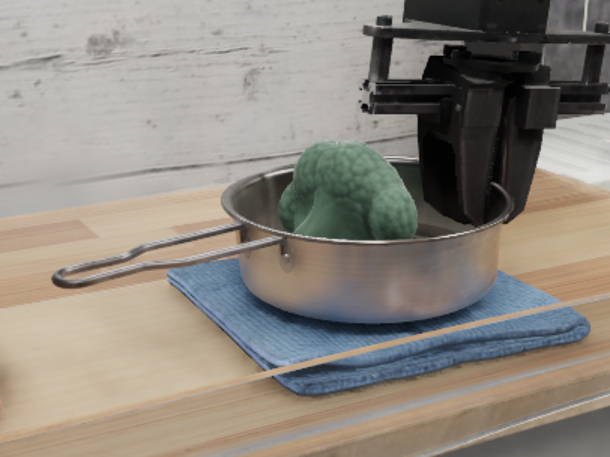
est. distance point (32,317) to the silver metal pan @ (427,284) - 14 centimetres.
distance between point (538,439) and point (256,265) - 11 centimetres.
how much farther point (585,268) is than the silver metal pan @ (427,284) - 9 centimetres.
point (256,265) camera range - 33 centimetres.
viewer distance to point (71,322) - 36 centimetres.
true distance point (71,322) to point (424,283) - 12 centimetres.
point (32,317) distance from viewpoint - 36 centimetres.
